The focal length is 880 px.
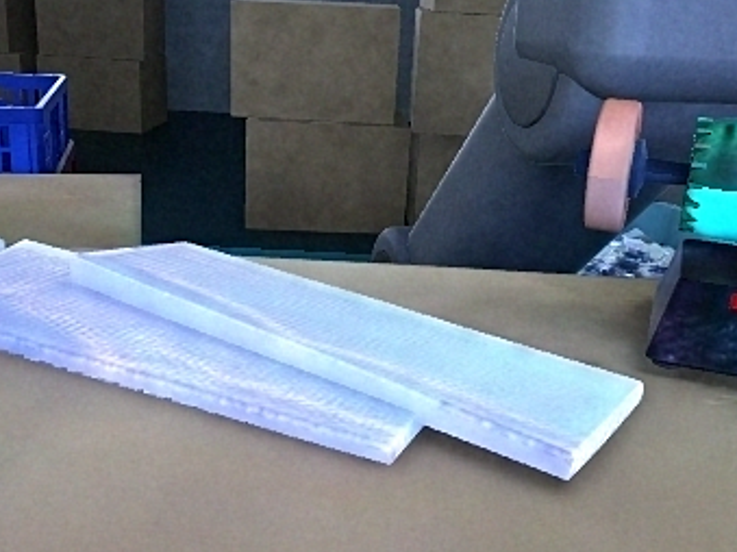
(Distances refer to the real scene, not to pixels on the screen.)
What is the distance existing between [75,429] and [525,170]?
0.46 m

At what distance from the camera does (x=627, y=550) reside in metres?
0.31

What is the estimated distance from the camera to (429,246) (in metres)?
0.92

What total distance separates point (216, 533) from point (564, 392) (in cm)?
17.0

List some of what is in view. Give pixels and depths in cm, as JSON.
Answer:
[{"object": "white slab", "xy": [538, 422], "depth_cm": 36.0}]

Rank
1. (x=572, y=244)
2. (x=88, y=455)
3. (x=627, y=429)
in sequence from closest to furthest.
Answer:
(x=88, y=455)
(x=627, y=429)
(x=572, y=244)

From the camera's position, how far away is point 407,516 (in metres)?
0.32

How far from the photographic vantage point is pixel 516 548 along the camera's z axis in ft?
1.00

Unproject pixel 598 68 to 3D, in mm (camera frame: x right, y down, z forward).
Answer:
(150, -135, 575)

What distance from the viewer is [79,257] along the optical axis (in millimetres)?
494

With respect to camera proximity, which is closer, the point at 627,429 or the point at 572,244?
the point at 627,429

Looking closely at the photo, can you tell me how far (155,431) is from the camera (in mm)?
367

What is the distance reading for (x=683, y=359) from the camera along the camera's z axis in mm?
448

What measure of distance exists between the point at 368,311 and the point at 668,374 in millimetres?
158

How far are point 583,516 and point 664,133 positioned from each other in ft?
1.28

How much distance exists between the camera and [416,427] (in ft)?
1.23

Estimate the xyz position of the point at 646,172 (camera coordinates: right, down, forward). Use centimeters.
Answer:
(15.3, -5.6, 48.5)
